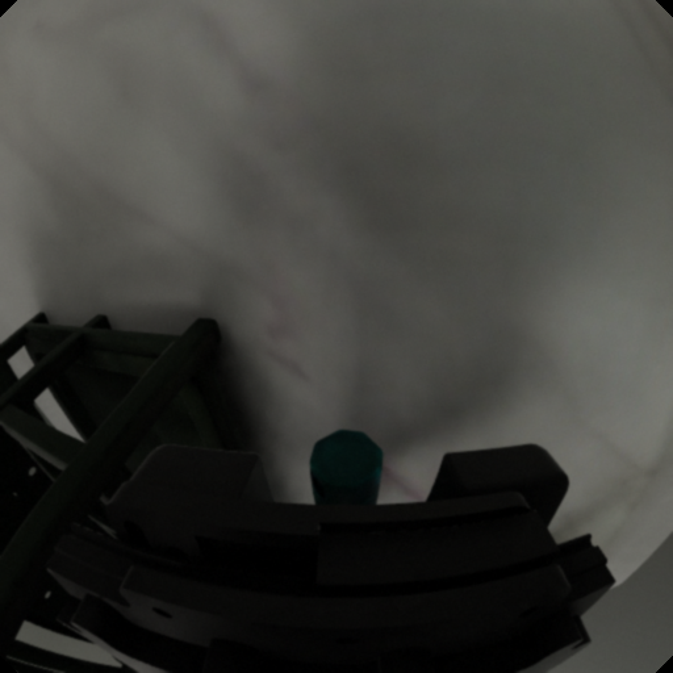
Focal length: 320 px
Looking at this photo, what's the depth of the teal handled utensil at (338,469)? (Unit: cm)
9.0 centimetres
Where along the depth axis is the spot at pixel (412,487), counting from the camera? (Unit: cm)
17.3 centimetres
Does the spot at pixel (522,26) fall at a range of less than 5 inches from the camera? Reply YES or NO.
YES
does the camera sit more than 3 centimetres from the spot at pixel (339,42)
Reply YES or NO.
YES
